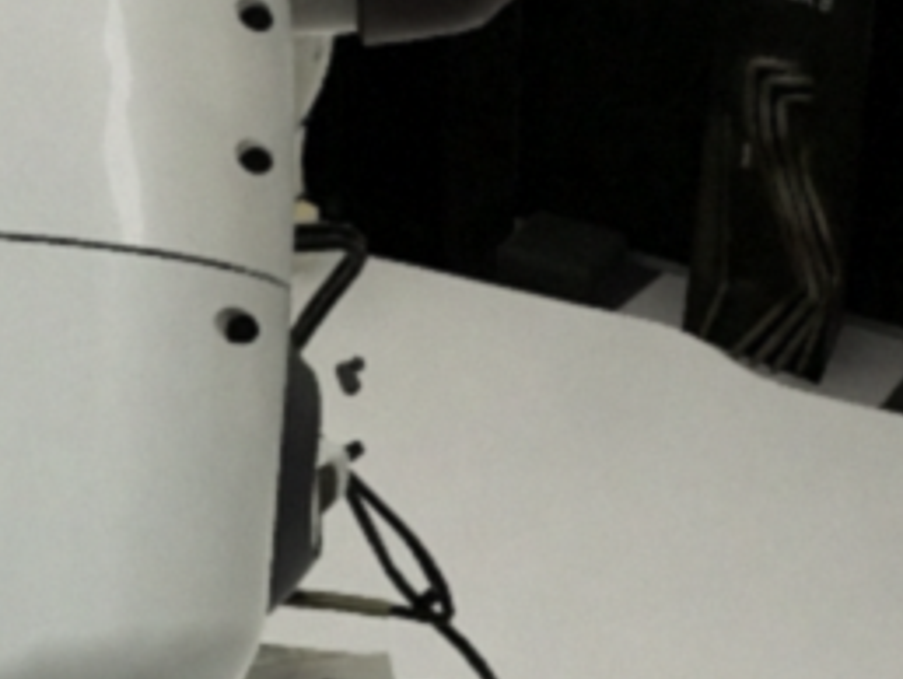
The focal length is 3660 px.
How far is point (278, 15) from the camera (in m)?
0.73
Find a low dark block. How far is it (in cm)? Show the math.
Location: (593, 253)
Opposite edges: (507, 241), (618, 272)
Span in the image = sqrt((618 - 507)^2 + (272 - 241)^2) = 115 px
True span: about 6.9 cm
Distance from the camera = focal length * true span / span in the image = 3660 * 6.9 / 115 = 219.6 cm
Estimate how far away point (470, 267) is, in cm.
217.9
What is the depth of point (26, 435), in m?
0.70
